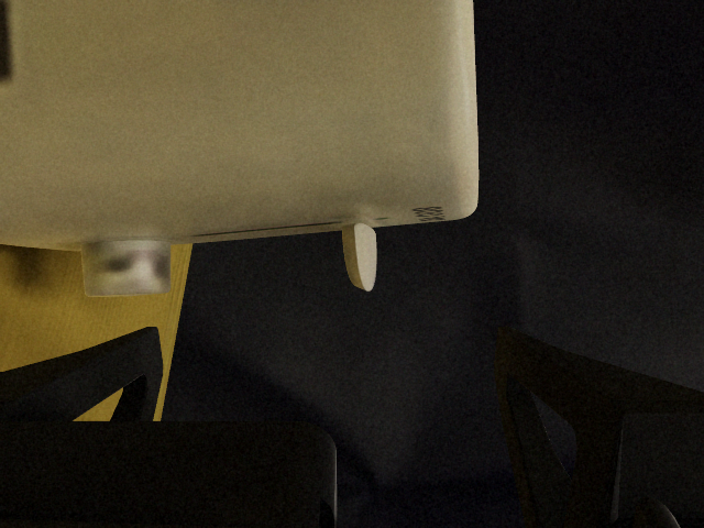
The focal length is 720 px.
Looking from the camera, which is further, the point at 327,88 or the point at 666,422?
the point at 327,88

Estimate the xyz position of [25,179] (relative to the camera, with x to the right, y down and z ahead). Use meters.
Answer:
(-0.086, -0.022, 0.189)

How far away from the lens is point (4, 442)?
0.351 ft

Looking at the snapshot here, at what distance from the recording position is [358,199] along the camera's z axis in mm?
193

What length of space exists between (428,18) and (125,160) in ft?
0.27

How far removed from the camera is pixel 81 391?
14.0 cm

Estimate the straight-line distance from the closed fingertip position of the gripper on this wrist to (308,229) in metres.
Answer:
0.06

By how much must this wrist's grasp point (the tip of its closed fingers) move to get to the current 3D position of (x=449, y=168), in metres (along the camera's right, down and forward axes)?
(0.031, -0.046, -0.011)

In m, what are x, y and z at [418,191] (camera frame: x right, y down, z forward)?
(0.018, -0.019, 0.190)

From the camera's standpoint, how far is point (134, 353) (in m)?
0.17

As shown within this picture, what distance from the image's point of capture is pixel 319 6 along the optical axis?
0.17 metres

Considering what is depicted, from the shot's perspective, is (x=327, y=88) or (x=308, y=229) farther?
(x=308, y=229)

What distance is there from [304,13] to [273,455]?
0.357 feet

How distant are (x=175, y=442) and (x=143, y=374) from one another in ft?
0.24

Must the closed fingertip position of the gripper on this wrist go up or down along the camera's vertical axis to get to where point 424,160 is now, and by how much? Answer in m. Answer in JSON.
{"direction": "up", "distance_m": 0.048}

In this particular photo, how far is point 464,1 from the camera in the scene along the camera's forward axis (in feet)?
0.55

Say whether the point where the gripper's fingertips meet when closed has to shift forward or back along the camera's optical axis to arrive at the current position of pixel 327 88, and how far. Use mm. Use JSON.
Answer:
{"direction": "back", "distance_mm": 20}

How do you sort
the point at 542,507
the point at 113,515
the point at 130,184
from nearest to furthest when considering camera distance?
the point at 113,515
the point at 542,507
the point at 130,184

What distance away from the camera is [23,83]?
181 millimetres

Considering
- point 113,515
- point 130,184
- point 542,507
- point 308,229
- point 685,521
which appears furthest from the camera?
point 308,229

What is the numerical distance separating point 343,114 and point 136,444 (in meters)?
0.10

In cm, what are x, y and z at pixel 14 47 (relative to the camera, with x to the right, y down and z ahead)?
(-8.4, -5.4, 18.0)

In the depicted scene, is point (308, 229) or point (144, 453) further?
point (308, 229)

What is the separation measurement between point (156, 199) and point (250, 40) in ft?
0.16

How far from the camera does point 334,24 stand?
0.17 m

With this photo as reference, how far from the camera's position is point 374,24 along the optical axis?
0.17m
